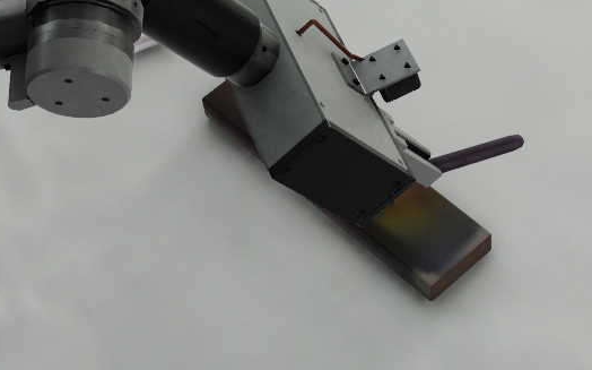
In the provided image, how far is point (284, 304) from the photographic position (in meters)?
1.065

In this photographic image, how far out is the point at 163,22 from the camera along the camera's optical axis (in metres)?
0.830

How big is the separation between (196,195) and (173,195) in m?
0.016

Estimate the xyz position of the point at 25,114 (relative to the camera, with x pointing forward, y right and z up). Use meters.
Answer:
(1.182, -0.198, 0.051)

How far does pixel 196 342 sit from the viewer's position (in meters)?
1.054

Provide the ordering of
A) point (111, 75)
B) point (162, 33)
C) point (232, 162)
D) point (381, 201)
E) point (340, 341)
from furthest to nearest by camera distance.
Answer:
point (232, 162) > point (340, 341) > point (381, 201) > point (162, 33) > point (111, 75)

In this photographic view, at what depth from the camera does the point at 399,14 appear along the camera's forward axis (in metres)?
1.205

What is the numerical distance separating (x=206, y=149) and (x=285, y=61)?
27.4cm

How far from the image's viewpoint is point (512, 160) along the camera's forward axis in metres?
1.117

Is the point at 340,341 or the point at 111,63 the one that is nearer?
the point at 111,63

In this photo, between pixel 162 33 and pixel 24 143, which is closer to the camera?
pixel 162 33

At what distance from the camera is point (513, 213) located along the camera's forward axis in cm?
109.0

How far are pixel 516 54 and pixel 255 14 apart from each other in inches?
12.50

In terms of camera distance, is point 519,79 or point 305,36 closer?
point 305,36

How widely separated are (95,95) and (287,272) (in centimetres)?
33.5

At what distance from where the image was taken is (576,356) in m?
1.020

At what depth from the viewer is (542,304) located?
1.047 metres

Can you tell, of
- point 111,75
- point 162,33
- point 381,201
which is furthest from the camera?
point 381,201

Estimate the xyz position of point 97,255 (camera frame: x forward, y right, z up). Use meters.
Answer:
(1.104, -0.136, -0.048)

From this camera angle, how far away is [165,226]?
1.111 metres

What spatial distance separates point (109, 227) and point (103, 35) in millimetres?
370

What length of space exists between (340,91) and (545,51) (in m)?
0.312

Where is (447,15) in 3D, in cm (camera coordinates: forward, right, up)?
(119.9, 11.3, 12.6)
